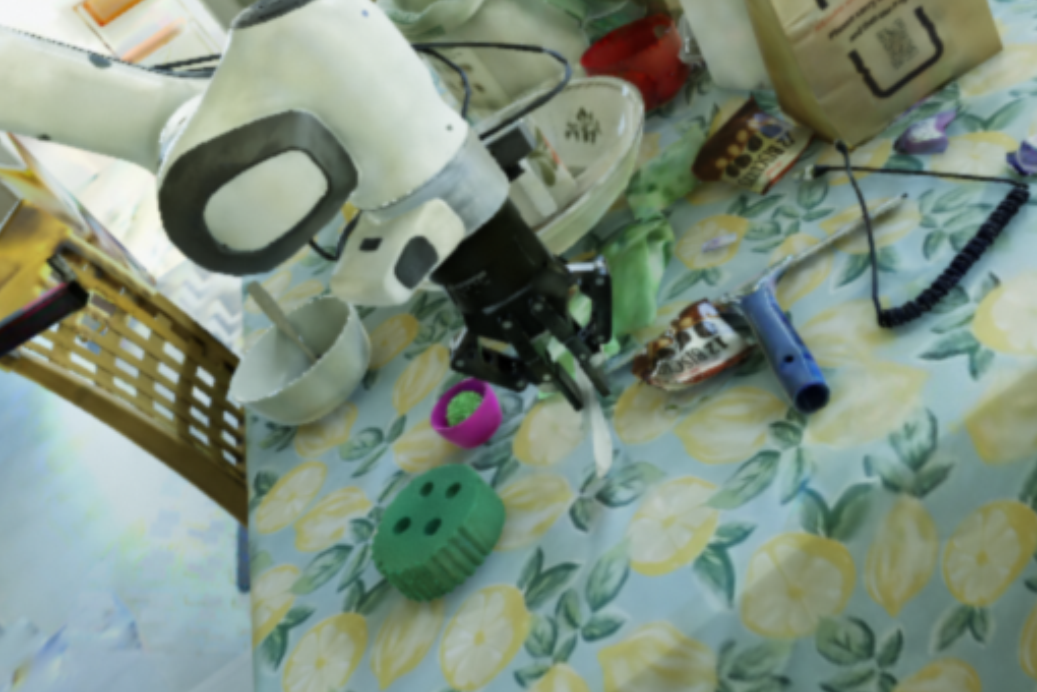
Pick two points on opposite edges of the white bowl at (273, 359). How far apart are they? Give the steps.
Real size ≈ 13.2 cm
Opposite edges: (258, 412), (357, 313)
Size in the image = √((357 - 258)² + (412 - 313)²) = 140 px
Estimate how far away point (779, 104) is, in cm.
105.7
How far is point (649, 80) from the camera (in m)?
1.20
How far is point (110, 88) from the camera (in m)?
0.67
